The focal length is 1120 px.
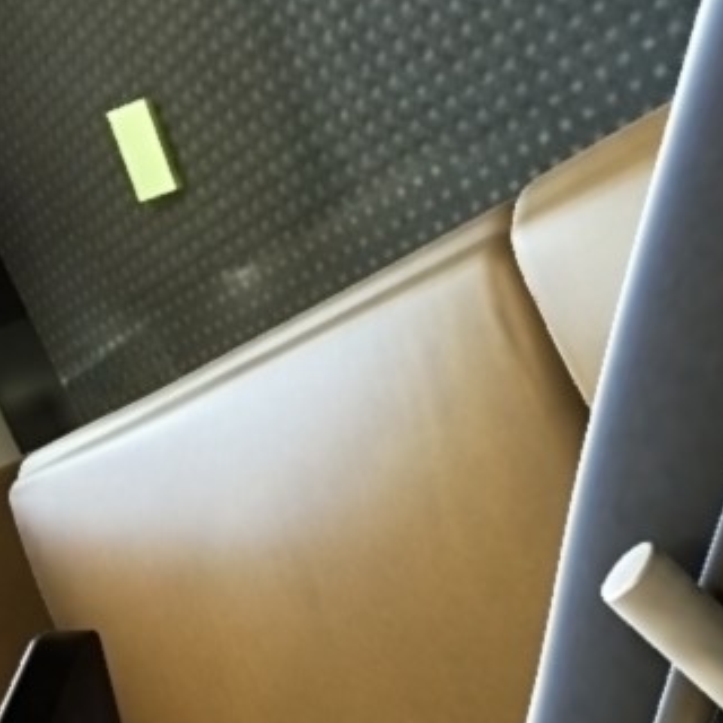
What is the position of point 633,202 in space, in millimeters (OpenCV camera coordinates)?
(111, -65, 443)

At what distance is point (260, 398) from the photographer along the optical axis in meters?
0.652

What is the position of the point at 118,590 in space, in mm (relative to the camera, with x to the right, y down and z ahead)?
(-163, 156, 801)

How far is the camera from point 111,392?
1668 mm

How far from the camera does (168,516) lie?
0.731m

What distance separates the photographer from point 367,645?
2.022 ft

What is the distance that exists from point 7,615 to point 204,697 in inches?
9.53

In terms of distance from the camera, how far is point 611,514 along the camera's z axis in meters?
0.111

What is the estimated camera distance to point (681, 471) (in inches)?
4.08

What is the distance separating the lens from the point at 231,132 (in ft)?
4.270

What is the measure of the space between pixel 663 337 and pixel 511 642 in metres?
0.470

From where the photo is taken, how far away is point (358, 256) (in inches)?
48.31

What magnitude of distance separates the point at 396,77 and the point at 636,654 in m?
1.045

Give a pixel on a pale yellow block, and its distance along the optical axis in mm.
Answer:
(138, 145), 1412 mm
